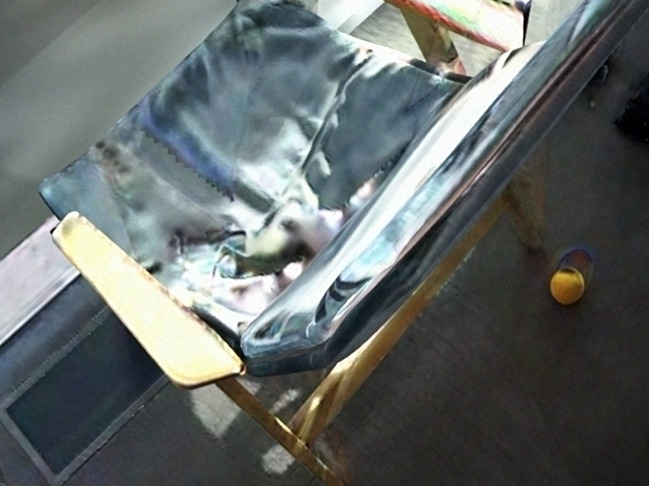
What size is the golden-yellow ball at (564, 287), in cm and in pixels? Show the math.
Real size: about 6.9 cm
Edges: (555, 297), (579, 273)
Apparent size = sqrt((579 - 555)^2 + (297 - 273)^2) = 34 px
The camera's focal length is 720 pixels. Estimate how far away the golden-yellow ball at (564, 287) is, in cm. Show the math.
Distance = focal length * real size / apparent size = 720 * 6.9 / 34 = 146.1 cm
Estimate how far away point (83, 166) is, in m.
1.31
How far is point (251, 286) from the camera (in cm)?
118.6
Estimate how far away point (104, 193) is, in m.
1.27
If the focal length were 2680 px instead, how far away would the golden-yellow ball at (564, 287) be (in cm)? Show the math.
Distance = focal length * real size / apparent size = 2680 * 6.9 / 34 = 543.9 cm
